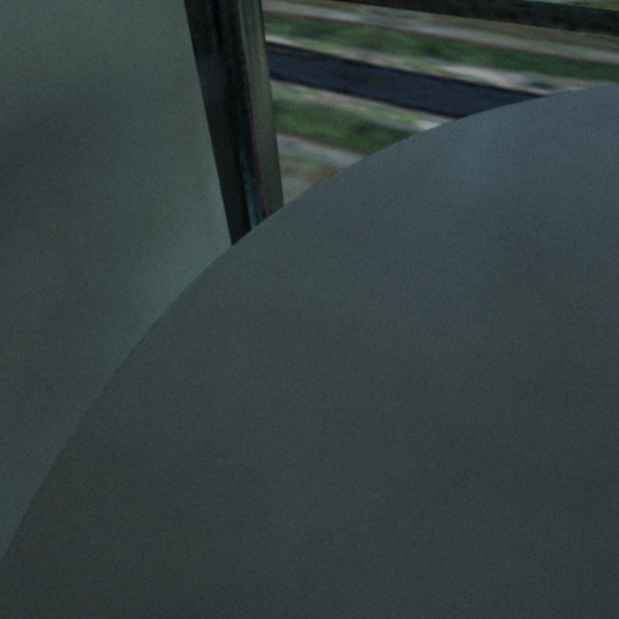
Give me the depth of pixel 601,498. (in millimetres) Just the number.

300

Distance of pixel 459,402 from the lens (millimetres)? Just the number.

339

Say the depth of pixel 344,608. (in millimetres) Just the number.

276

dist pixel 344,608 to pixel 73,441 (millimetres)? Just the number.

158

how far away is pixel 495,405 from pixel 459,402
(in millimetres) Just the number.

18

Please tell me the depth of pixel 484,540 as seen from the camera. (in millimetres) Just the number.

291

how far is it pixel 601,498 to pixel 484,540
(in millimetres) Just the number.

59

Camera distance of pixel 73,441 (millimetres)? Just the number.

337

